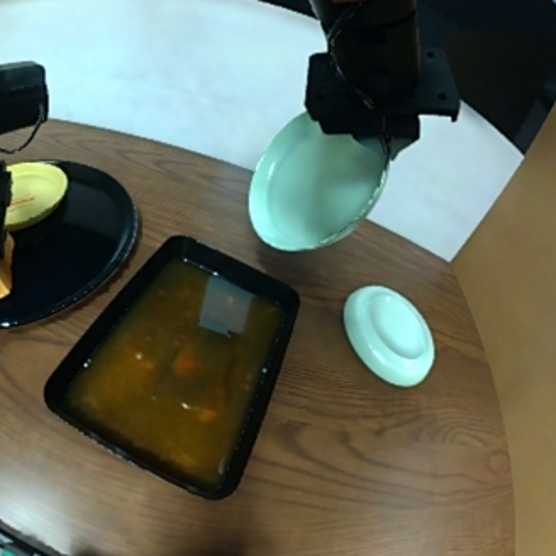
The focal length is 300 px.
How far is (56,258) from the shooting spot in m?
0.31

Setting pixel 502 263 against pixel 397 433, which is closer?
pixel 397 433

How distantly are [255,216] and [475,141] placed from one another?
0.58m

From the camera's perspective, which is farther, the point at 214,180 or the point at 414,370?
the point at 214,180

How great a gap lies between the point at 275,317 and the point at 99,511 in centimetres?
29.8

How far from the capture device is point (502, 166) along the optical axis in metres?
0.57

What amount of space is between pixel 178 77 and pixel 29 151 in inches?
14.12

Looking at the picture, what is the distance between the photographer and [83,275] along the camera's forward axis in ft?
1.03

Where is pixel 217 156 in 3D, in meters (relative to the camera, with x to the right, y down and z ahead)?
(-0.133, -0.282, 0.646)

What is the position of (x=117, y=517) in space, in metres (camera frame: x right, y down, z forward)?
(-0.129, 0.207, 0.171)

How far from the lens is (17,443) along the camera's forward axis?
6.57 inches

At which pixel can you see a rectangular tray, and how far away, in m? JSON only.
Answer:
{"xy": [138, 363], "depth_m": 0.269}

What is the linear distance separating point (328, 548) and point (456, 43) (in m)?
0.87

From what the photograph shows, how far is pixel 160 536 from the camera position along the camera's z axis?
0.574 feet

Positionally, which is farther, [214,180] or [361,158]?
[214,180]

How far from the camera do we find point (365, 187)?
272mm

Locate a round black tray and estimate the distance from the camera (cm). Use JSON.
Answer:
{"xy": [97, 209], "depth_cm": 39.6}

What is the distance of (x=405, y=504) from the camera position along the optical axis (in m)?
0.28

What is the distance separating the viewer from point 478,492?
0.32m
